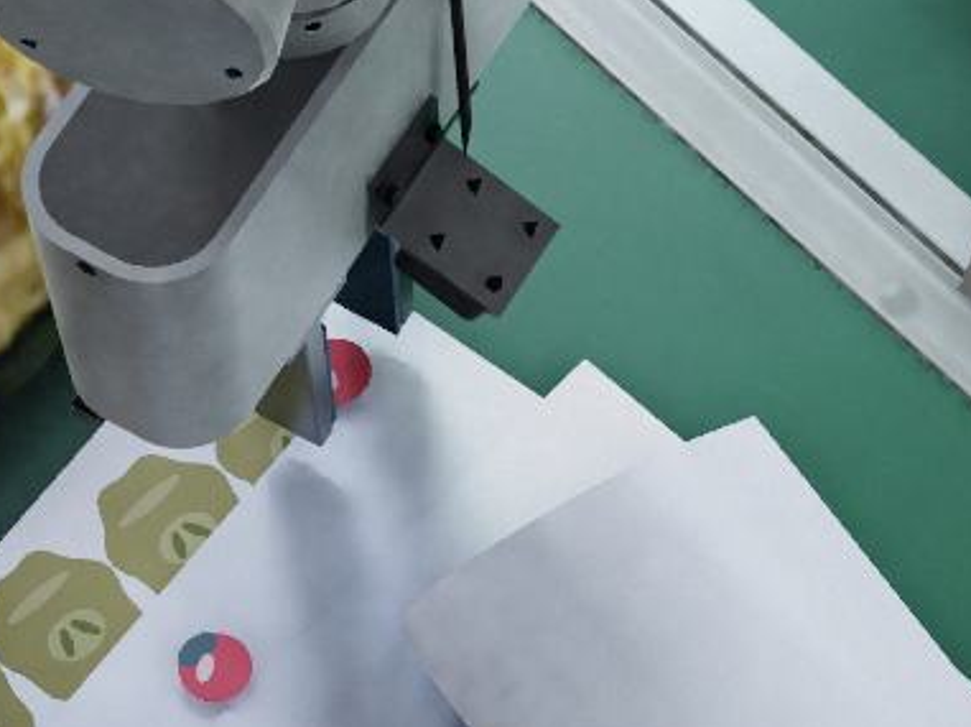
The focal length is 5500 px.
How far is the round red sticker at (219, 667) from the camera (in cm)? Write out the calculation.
Real size: about 1.8 cm
Endpoints: (178, 667), (252, 667)
Size in pixels = 252 - 178 = 74 px
Distance = focal length * real size / size in pixels = 5500 * 1.8 / 74 = 133.8 cm
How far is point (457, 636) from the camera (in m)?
1.29
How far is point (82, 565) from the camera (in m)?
1.34
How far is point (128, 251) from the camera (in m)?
1.15
